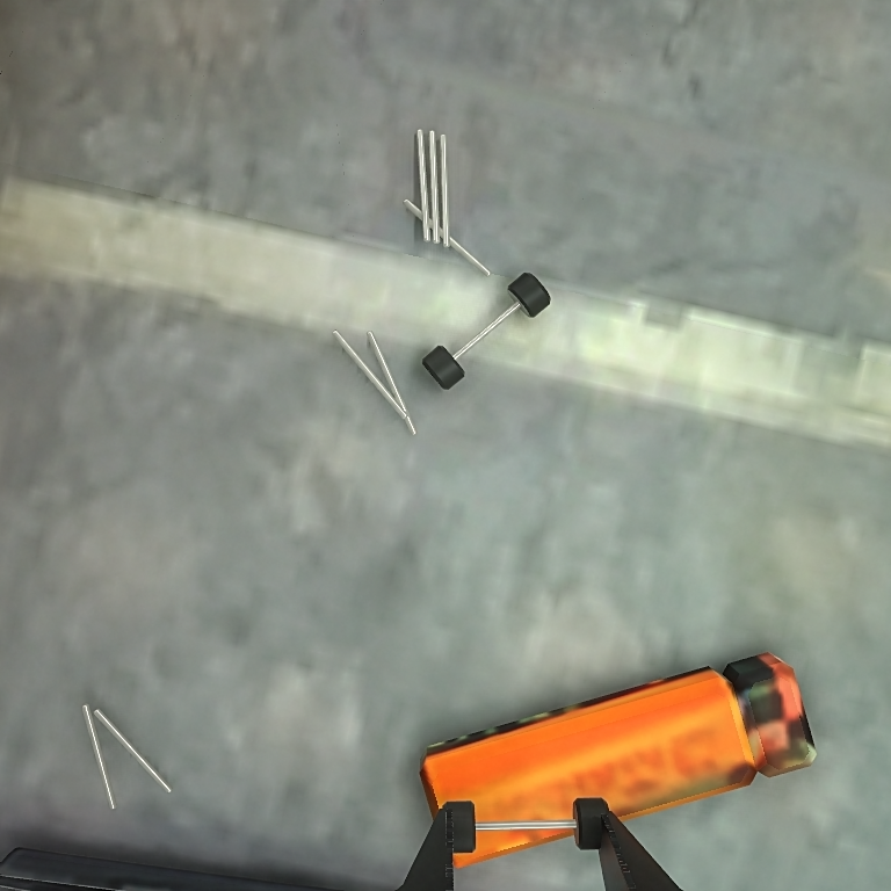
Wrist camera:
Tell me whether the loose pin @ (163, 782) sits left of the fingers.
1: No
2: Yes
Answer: 2
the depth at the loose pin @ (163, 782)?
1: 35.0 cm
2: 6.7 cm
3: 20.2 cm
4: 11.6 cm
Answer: 3
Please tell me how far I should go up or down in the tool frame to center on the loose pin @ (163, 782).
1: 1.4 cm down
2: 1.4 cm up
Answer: 1
